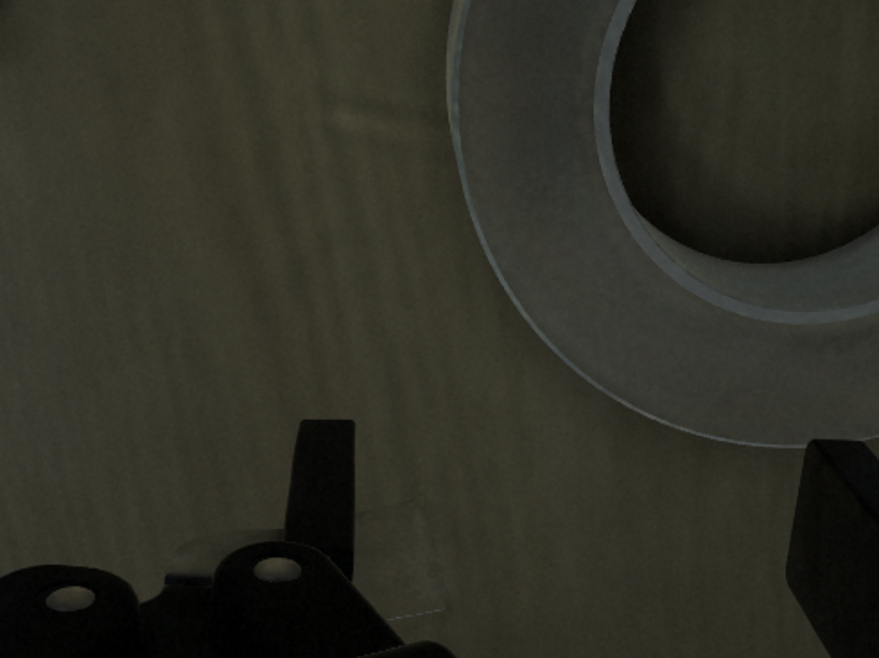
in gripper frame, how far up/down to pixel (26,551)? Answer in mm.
down by 67 mm
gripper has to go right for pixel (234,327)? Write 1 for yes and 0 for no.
0
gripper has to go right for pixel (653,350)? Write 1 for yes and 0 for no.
1
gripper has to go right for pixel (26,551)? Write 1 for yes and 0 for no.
0
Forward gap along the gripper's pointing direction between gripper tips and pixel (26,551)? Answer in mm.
104 mm
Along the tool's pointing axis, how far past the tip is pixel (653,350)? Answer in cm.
7.2 cm
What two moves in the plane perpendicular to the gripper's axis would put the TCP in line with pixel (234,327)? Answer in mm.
left by 54 mm / down by 13 mm
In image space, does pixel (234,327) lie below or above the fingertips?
above
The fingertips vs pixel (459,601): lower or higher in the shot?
higher
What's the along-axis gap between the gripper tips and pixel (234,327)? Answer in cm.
10.3 cm
